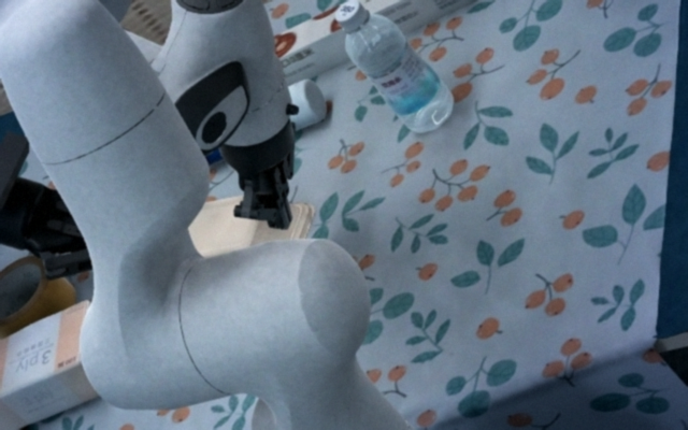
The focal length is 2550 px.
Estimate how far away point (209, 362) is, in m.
1.963
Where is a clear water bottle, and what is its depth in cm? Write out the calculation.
Pixel: (414, 91)
Edges: (377, 89), (419, 55)
Size in the image = √((419 - 377)² + (89 - 55)²) = 54 px
True size ≈ 5.5 cm
Distance = focal length · true size / size in the image = 2550 · 5.5 / 54 = 259.7 cm
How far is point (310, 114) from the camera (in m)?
2.730
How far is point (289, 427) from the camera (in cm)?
200.6
